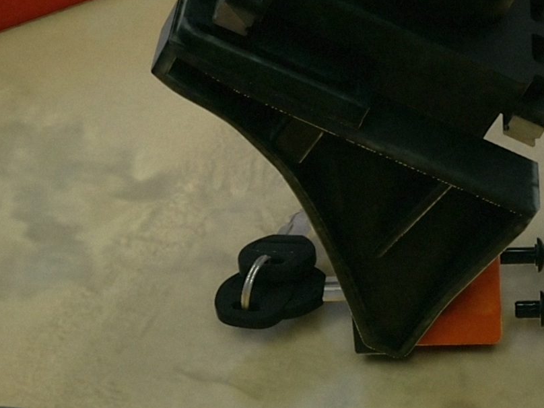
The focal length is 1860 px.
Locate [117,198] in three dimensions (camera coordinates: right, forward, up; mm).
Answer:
(-52, 625, 2)

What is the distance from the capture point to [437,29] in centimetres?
45.6

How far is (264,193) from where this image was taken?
2.016 ft

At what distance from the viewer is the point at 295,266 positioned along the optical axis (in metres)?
0.54

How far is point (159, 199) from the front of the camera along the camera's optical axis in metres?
0.62

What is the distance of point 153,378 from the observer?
546 millimetres

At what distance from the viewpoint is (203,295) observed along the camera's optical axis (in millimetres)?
575

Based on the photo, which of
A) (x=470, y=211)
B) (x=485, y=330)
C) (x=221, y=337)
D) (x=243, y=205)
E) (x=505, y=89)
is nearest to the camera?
(x=505, y=89)

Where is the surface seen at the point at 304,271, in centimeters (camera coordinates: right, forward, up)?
(1.0, 54.3, -2.0)

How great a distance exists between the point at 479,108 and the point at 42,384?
0.15 metres

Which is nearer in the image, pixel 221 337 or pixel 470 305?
pixel 470 305

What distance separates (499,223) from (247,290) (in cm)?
8.8

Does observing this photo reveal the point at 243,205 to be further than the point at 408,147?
Yes

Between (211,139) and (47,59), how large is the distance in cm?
9.5

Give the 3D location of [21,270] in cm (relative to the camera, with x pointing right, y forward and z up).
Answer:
(-8.1, 60.0, -2.1)

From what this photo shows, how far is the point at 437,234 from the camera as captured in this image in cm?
49.6

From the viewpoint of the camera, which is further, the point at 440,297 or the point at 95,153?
the point at 95,153

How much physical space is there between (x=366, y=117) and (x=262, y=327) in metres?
0.10

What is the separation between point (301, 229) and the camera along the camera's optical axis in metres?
0.56

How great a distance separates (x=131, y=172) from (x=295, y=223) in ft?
0.29

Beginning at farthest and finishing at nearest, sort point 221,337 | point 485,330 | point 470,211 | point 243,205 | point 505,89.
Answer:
point 243,205
point 221,337
point 485,330
point 470,211
point 505,89

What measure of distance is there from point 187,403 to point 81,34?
228mm

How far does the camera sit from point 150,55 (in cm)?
69.8
